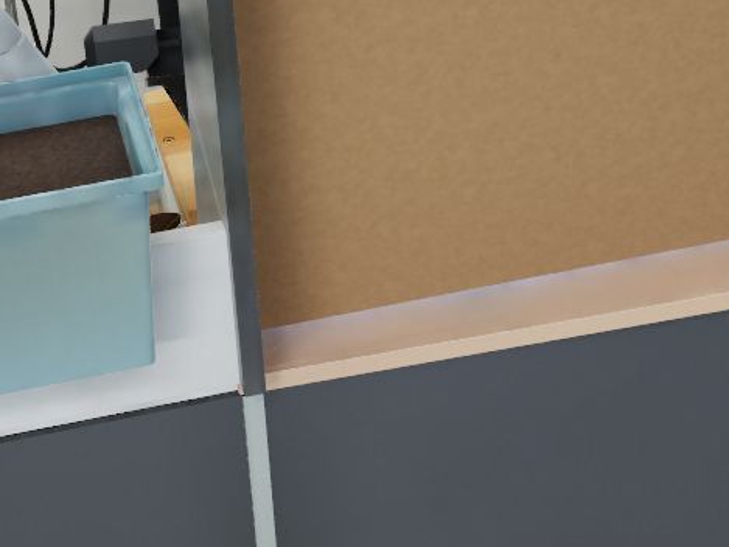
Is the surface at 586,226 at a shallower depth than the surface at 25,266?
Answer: No.
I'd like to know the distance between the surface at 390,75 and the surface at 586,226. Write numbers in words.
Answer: Sixteen centimetres.
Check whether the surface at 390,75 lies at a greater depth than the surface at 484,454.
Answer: No.
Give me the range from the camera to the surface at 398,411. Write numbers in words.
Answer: Ninety-six centimetres.
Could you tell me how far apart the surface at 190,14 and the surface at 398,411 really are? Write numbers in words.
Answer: Twenty-six centimetres.
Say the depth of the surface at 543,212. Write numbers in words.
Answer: Ninety-five centimetres.
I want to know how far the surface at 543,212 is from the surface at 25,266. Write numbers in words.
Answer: Twenty-nine centimetres.
